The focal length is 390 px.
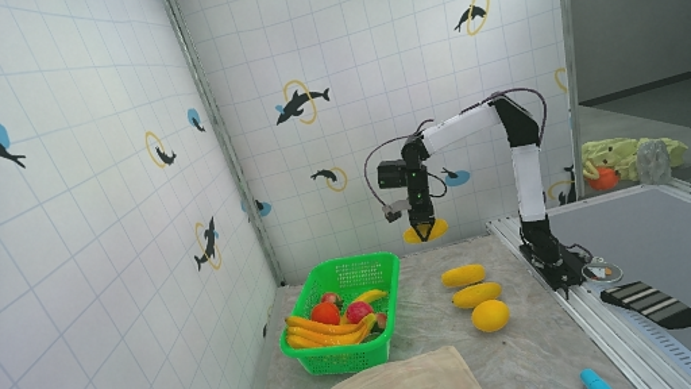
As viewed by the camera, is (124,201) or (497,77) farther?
(497,77)

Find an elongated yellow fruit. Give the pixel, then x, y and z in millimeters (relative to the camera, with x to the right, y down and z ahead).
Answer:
(468, 270), at (324, 200, 1019)

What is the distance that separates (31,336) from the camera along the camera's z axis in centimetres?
42.8

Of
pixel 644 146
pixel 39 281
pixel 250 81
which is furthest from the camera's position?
pixel 644 146

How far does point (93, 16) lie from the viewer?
0.714m

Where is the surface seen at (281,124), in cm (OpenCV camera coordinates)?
(-19.6, -21.2, 118.6)

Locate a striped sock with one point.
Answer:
(637, 301)

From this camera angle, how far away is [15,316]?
416 millimetres

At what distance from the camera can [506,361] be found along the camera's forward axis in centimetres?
78.6

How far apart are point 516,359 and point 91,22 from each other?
103.2cm

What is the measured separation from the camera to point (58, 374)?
447 mm

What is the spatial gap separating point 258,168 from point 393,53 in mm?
537

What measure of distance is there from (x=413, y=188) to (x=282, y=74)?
50.9 cm

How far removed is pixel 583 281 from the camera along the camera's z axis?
36.67 inches

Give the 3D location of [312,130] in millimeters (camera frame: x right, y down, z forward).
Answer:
(-102, -197, 1195)

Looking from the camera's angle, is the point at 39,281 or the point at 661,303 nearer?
the point at 39,281

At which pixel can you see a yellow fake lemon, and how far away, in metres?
[490,318], 0.842 metres

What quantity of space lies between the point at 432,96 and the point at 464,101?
102 mm

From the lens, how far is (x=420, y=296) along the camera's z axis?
3.450 ft

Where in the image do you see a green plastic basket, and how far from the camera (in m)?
(324, 274), 1.151 m

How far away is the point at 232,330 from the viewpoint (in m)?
0.919

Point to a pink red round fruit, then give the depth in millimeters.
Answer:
[355, 307], 966 millimeters
